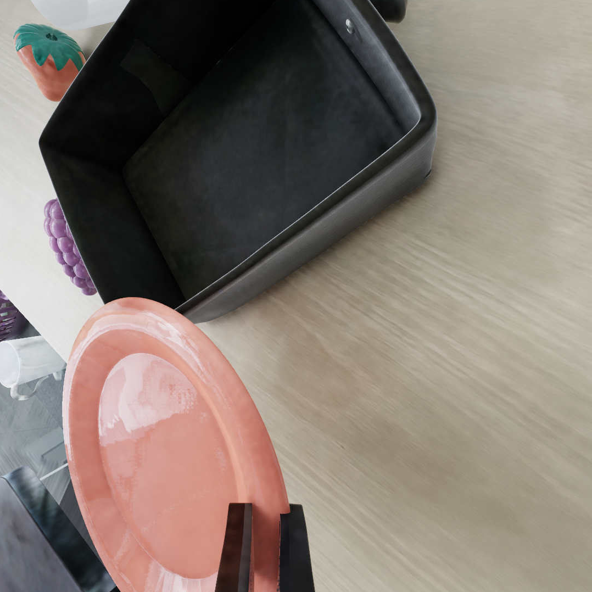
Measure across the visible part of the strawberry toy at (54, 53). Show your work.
Physical size ≈ 4.3 cm
Endpoints: (28, 70), (75, 41)
Size in pixels = √((75 - 28)² + (70 - 41)²) = 55 px
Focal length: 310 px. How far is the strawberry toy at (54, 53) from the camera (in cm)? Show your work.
Distance = focal length · physical size / size in pixels = 310 · 4.3 / 55 = 24.2 cm
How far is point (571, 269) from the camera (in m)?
0.133
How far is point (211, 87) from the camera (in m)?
0.192
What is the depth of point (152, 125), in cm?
21.3
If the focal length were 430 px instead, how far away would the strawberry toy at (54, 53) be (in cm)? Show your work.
Distance = focal length · physical size / size in pixels = 430 · 4.3 / 55 = 33.6 cm
